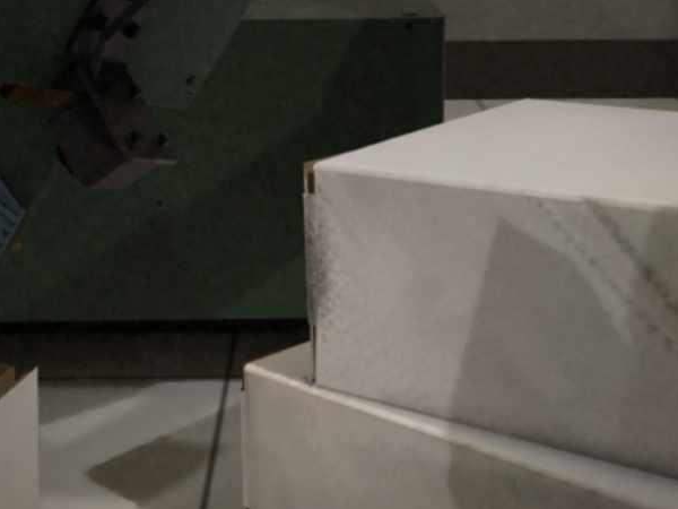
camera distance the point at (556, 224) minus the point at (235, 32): -0.301 m
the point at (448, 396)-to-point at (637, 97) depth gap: 1.539 m
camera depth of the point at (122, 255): 0.866 m
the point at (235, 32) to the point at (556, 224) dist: 0.356 m
